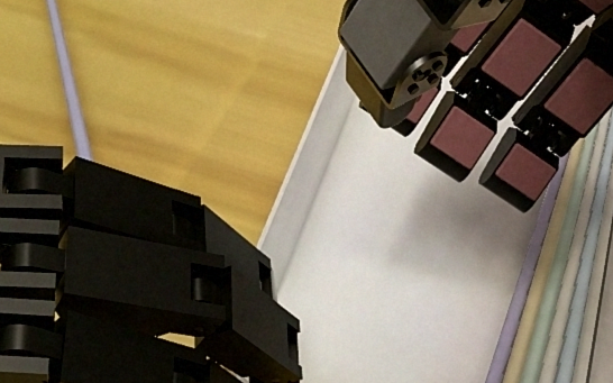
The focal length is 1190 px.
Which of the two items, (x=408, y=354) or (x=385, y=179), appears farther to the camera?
(x=385, y=179)

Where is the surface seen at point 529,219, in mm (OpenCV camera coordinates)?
(119, 15, 630)

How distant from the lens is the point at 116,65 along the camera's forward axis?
0.71 metres

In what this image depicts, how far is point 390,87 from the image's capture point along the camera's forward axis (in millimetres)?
403

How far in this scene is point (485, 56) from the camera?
54.0 centimetres

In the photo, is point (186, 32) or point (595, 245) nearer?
point (595, 245)

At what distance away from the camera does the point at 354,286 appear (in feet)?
2.00

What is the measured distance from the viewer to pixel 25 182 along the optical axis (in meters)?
0.44

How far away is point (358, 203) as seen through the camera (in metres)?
0.64

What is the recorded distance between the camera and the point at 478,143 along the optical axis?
0.55 m

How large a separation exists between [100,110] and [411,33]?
1.118ft

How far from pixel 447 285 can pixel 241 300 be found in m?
0.17

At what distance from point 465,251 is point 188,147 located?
0.552 ft

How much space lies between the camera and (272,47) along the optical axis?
28.04 inches

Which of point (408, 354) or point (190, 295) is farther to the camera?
point (408, 354)

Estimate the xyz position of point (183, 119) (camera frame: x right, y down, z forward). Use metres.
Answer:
(-0.070, -0.041, 0.684)

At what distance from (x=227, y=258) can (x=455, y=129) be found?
12.6 centimetres
